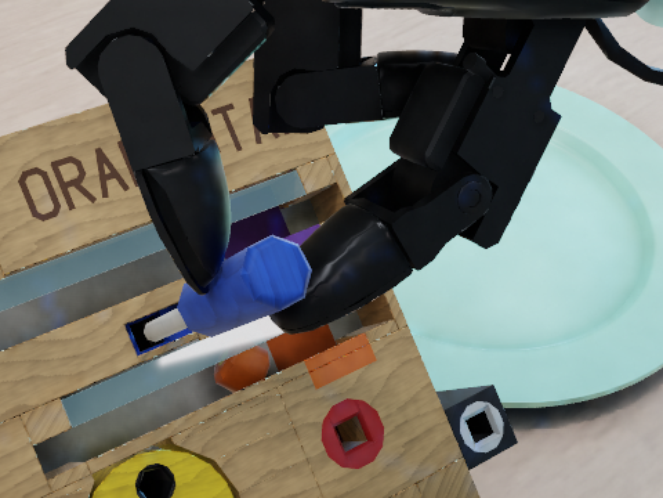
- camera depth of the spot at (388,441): 0.36 m
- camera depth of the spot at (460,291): 0.53 m
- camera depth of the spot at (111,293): 0.35 m
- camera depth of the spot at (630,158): 0.60 m
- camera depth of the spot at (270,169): 0.36 m
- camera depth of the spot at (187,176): 0.23 m
